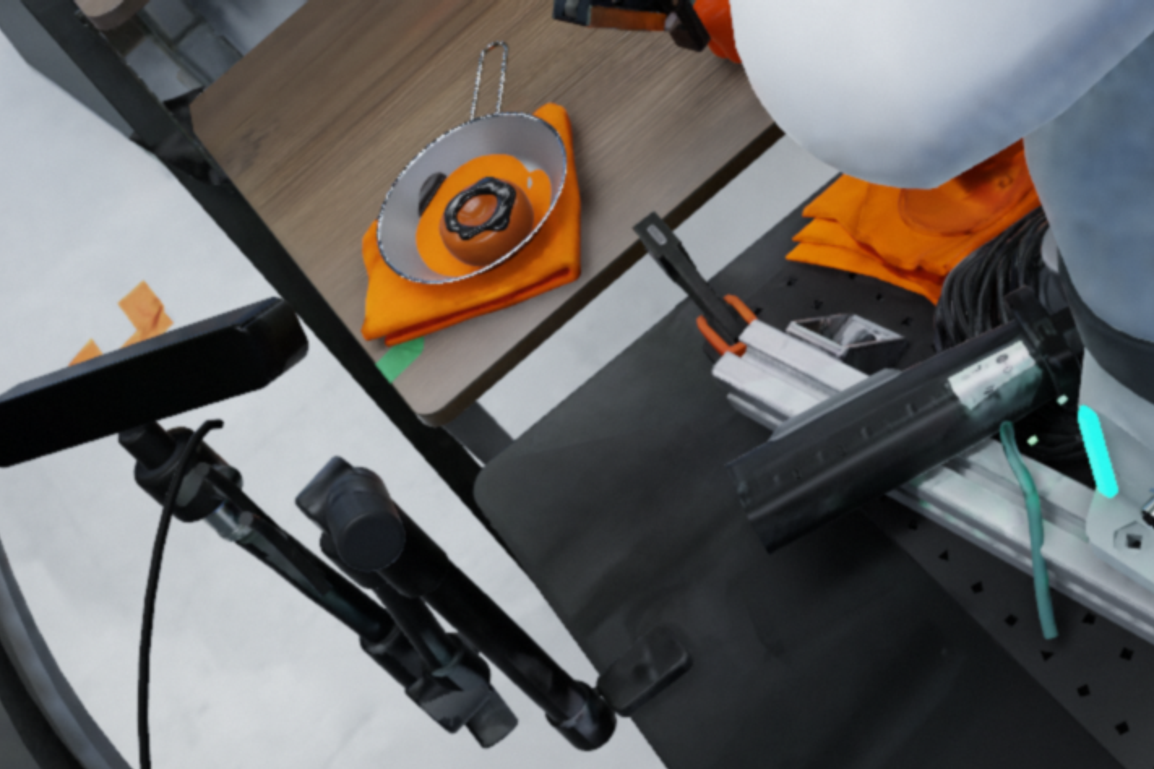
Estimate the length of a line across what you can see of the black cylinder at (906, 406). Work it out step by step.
Real span ≈ 5.4 cm
Opposite edges: (887, 368), (936, 467)
Span in pixels = √((936 − 887)² + (467 − 368)²) = 110 px
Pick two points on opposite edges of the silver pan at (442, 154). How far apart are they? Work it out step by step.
Real span ≈ 13.5 cm
Opposite edges: (416, 282), (529, 113)
Span in pixels = √((529 − 416)² + (282 − 113)²) = 203 px
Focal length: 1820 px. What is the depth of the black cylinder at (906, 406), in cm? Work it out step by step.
Distance from the camera = focal length × real span / span in pixels = 1820 × 5.4 / 110 = 89.3 cm
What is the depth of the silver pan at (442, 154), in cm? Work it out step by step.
Distance from the camera = focal length × real span / span in pixels = 1820 × 13.5 / 203 = 121.0 cm
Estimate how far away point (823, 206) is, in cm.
103.3
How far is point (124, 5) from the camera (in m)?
1.298
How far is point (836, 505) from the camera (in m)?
0.860
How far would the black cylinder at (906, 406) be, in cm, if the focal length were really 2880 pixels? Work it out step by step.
Distance from the camera = focal length × real span / span in pixels = 2880 × 5.4 / 110 = 141.4 cm
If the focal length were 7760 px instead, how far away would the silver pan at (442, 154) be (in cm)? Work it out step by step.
Distance from the camera = focal length × real span / span in pixels = 7760 × 13.5 / 203 = 516.1 cm
